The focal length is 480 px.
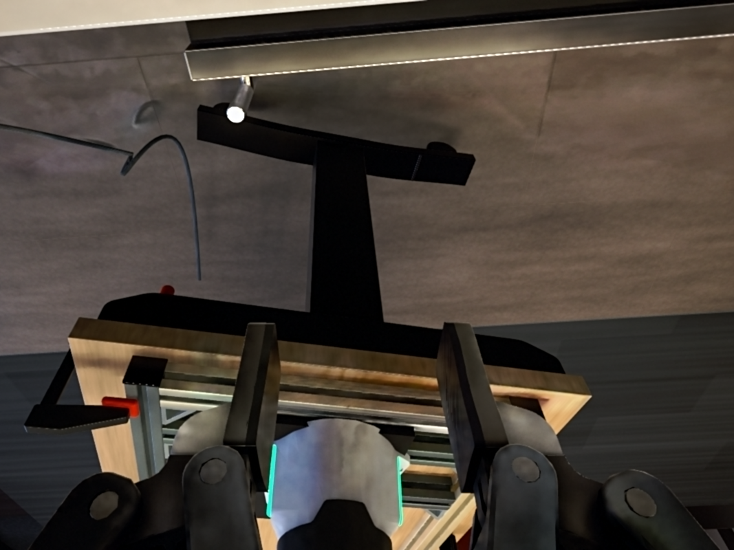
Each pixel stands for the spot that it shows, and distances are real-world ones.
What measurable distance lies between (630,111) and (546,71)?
0.802ft

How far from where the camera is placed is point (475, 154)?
121.7 cm

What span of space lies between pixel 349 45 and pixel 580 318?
1.558m

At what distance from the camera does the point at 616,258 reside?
1468mm

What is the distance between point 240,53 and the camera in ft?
0.915

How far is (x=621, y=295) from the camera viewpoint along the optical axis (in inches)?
61.86

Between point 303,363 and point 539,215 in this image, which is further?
point 539,215

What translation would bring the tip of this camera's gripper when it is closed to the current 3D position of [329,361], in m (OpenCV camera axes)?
(-0.041, 0.081, 0.407)

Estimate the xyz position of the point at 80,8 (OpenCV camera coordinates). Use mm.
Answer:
(-132, -123, 212)

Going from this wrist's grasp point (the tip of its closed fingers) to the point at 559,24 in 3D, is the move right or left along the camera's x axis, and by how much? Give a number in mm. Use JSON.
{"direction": "right", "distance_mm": 113}

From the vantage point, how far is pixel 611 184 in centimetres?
130.0

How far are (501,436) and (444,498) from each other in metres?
0.666

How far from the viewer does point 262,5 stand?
0.217m

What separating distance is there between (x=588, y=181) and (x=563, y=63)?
1.095ft

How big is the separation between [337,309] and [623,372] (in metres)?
1.594

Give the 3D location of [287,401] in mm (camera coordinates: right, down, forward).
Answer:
(-87, 139, 517)

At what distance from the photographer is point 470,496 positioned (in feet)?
2.332

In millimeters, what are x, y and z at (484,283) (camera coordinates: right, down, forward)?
(363, 27, 1505)

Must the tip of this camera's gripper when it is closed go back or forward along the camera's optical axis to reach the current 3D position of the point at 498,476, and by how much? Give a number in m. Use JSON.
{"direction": "back", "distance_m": 0.044}

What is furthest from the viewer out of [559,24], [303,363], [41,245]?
[41,245]

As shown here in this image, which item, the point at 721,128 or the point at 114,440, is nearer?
the point at 114,440

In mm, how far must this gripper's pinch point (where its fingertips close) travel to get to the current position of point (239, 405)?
42

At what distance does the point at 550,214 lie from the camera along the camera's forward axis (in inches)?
53.15

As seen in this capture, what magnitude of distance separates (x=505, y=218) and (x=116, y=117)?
1033 millimetres

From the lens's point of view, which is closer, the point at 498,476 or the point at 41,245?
the point at 498,476

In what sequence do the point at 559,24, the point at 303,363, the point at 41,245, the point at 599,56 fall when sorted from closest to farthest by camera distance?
the point at 559,24 → the point at 303,363 → the point at 599,56 → the point at 41,245

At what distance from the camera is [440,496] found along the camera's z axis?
69.7 cm
